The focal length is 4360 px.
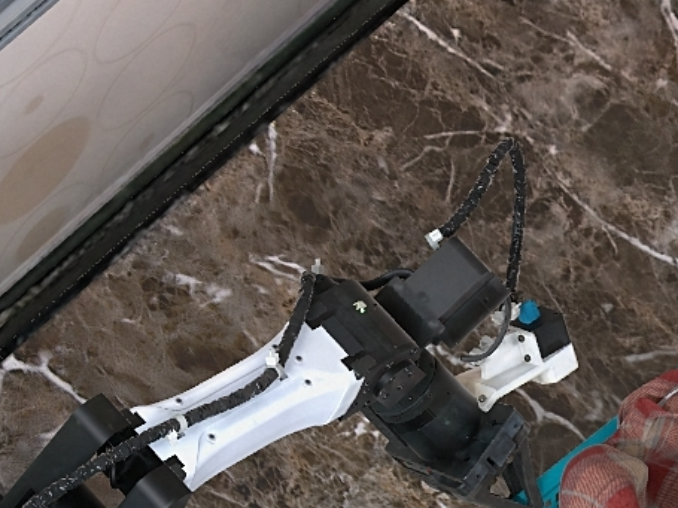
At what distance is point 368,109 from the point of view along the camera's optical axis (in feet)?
11.133

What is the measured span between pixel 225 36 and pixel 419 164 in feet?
0.589

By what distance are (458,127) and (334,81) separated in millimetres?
104

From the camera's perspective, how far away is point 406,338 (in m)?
2.932

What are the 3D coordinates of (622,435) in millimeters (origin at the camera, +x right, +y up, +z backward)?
(202, -130, -3110)

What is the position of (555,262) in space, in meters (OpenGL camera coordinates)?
(0.166, -0.007, -3.344)

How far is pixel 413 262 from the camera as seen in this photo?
10.958ft

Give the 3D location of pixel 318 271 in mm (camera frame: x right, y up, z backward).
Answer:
(-14, -12, -2962)

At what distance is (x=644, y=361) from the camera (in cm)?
331.3

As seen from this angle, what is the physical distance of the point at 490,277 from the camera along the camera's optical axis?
299.2 cm

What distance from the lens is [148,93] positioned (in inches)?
130.70

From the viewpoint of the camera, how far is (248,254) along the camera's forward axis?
10.951 feet

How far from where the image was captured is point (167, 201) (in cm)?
338.0

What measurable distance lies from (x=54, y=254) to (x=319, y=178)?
8.46 inches

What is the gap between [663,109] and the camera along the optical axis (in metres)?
3.403
